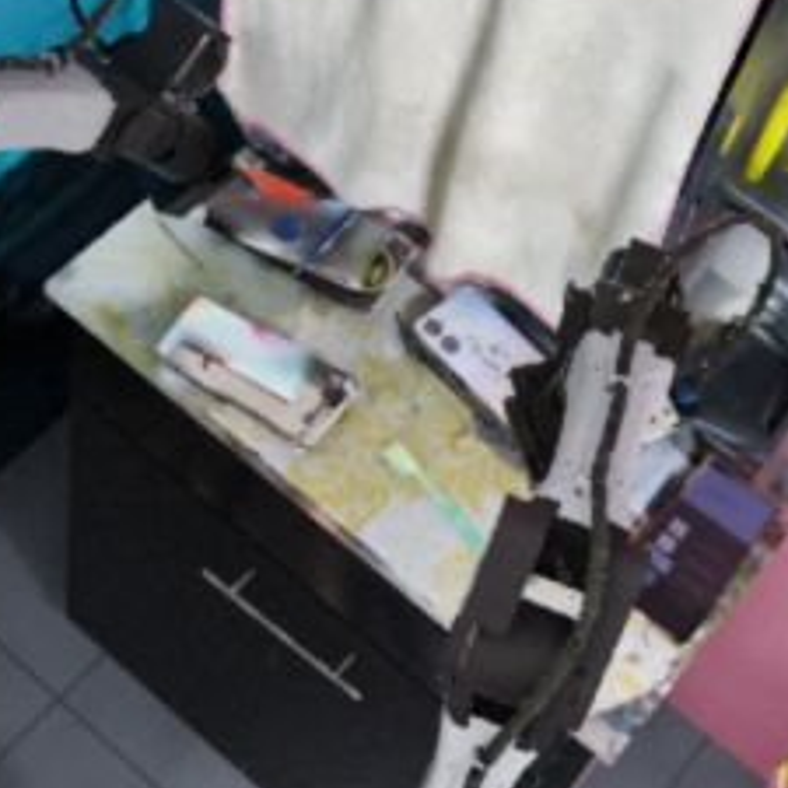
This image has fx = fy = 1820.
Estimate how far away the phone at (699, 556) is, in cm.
147.7
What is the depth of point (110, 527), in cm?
185.3
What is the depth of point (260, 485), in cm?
155.4
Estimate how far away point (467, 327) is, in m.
1.608
